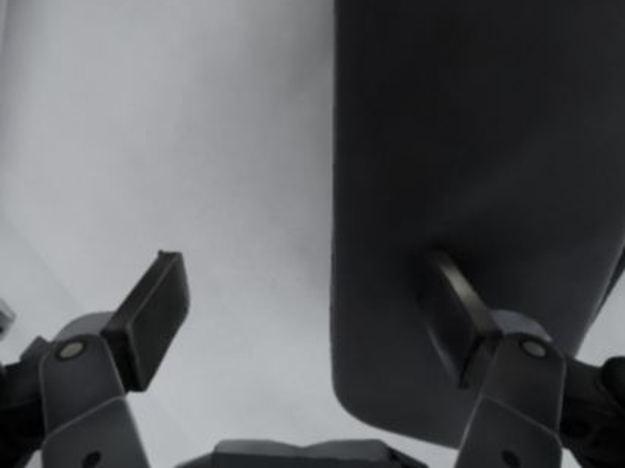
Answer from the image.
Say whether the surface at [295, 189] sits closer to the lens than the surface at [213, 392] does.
yes
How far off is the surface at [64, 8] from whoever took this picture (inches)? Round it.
9 inches
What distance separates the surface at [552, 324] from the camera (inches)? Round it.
5 inches
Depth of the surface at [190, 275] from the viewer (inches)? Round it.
12 inches
